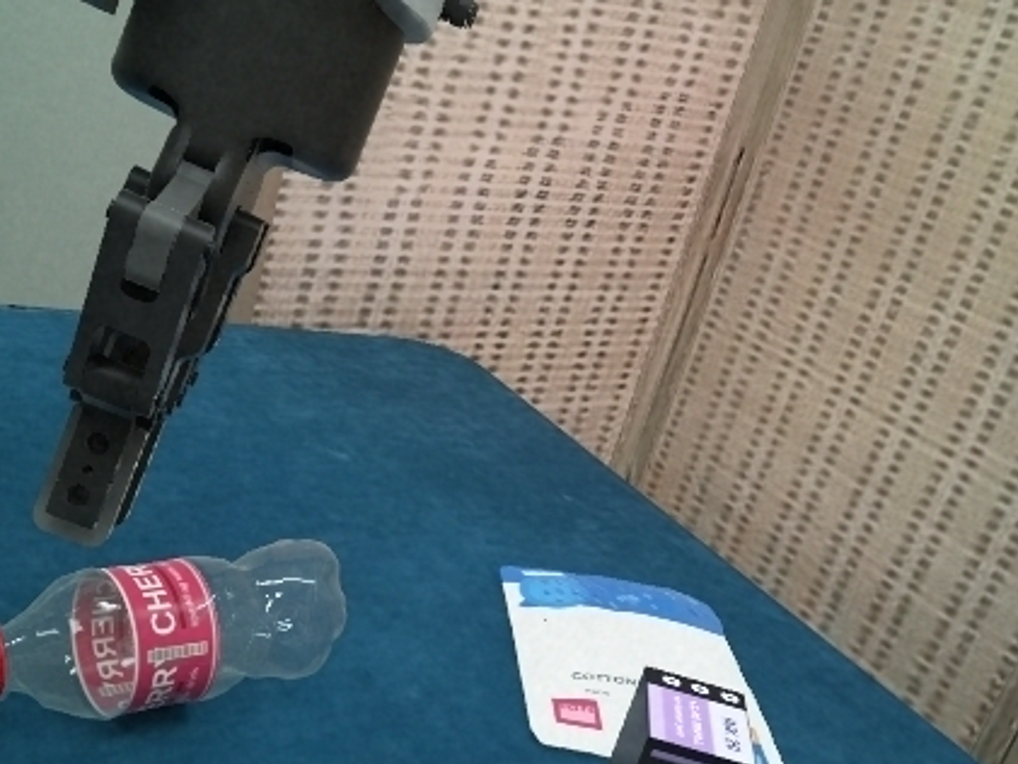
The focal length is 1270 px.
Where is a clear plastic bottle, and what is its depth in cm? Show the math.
Position in the image: (192, 622)
Edge pixels: (4, 657), (345, 607)
Size in the image = √((345 − 4)² + (657 − 607)²) = 345 px
True size ≈ 14.1 cm
Depth = focal length × true size ÷ size in the image = 1270 × 14.1 ÷ 345 = 51.9 cm
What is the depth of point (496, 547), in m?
0.754
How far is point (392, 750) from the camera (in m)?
0.548
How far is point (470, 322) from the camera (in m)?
1.096
